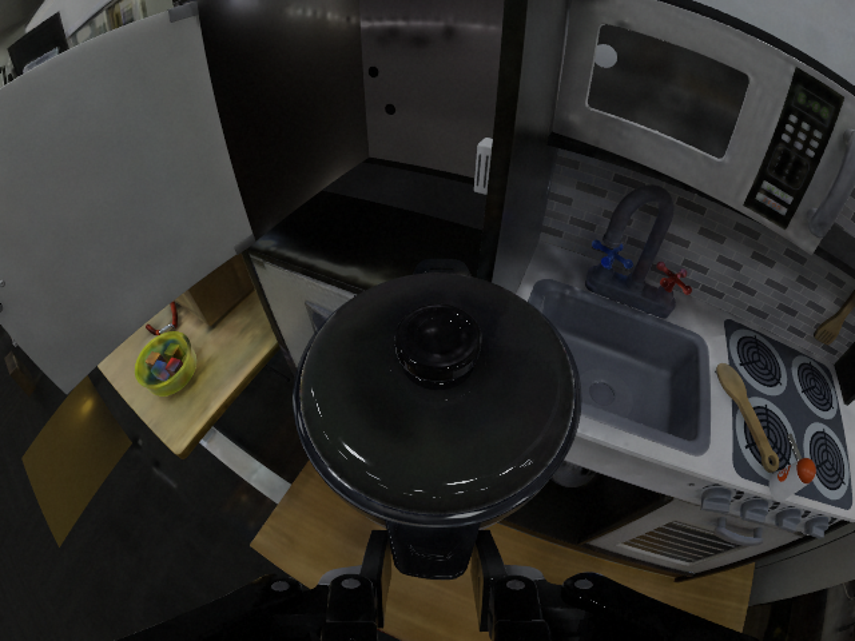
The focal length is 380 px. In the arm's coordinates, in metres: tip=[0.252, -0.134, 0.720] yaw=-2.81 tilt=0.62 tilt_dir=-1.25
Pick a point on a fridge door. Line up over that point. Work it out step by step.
Fridge door: pixel (120, 168)
Where the gripper would land: (426, 587)
Error right in the image ≈ -0.262 m
Error up in the image ≈ 0.232 m
Image right, in the arm's axes = (cos(yaw), sin(yaw)) = (cos(-2.81), sin(-2.81)) = (-0.946, -0.326)
Image up, in the arm's axes = (-sin(yaw), cos(yaw)) = (0.326, -0.946)
Move = error right * image right + error up * image up = -0.262 * (-0.946, -0.326) + 0.232 * (0.326, -0.946) = (0.323, -0.134) m
New position = tip + move = (0.252, -0.134) + (0.323, -0.134) = (0.575, -0.268) m
Length of the move = sqrt(0.323^2 + (-0.134)^2) = 0.350 m
Lined up already (within 0.02 m)? 0.350 >= 0.02, so no
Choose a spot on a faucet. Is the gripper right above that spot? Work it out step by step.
Faucet: pixel (664, 212)
Where the gripper would land: (426, 587)
Error right in the image ≈ 0.263 m
Error up in the image ≈ 0.303 m
Image right, in the arm's axes = (cos(yaw), sin(yaw)) = (cos(-2.81), sin(-2.81)) = (-0.946, -0.326)
Image up, in the arm's axes = (-sin(yaw), cos(yaw)) = (0.326, -0.946)
Move = error right * image right + error up * image up = 0.263 * (-0.946, -0.326) + 0.303 * (0.326, -0.946) = (-0.150, -0.372) m
New position = tip + move = (0.252, -0.134) + (-0.150, -0.372) = (0.102, -0.506) m
Length of the move = sqrt((-0.150)^2 + (-0.372)^2) = 0.401 m
Lined up (within 0.02 m)? 0.401 >= 0.02, so no
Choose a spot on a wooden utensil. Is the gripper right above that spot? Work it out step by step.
Wooden utensil: pixel (724, 375)
Where the gripper would land: (426, 587)
Error right in the image ≈ 0.370 m
Error up in the image ≈ 0.172 m
Image right, in the arm's axes = (cos(yaw), sin(yaw)) = (cos(-2.81), sin(-2.81)) = (-0.946, -0.326)
Image up, in the arm's axes = (-sin(yaw), cos(yaw)) = (0.326, -0.946)
Move = error right * image right + error up * image up = 0.370 * (-0.946, -0.326) + 0.172 * (0.326, -0.946) = (-0.294, -0.283) m
New position = tip + move = (0.252, -0.134) + (-0.294, -0.283) = (-0.042, -0.417) m
Length of the move = sqrt((-0.294)^2 + (-0.283)^2) = 0.408 m
Lined up (within 0.02 m)? 0.408 >= 0.02, so no
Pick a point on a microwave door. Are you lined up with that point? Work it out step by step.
Microwave door: pixel (775, 111)
Where the gripper would land: (426, 587)
Error right in the image ≈ 0.267 m
Error up in the image ≈ 0.213 m
Image right, in the arm's axes = (cos(yaw), sin(yaw)) = (cos(-2.81), sin(-2.81)) = (-0.946, -0.326)
Image up, in the arm's axes = (-sin(yaw), cos(yaw)) = (0.326, -0.946)
Move = error right * image right + error up * image up = 0.267 * (-0.946, -0.326) + 0.213 * (0.326, -0.946) = (-0.183, -0.289) m
New position = tip + move = (0.252, -0.134) + (-0.183, -0.289) = (0.069, -0.423) m
Length of the move = sqrt((-0.183)^2 + (-0.289)^2) = 0.342 m
Lined up (within 0.02 m)? 0.342 >= 0.02, so no
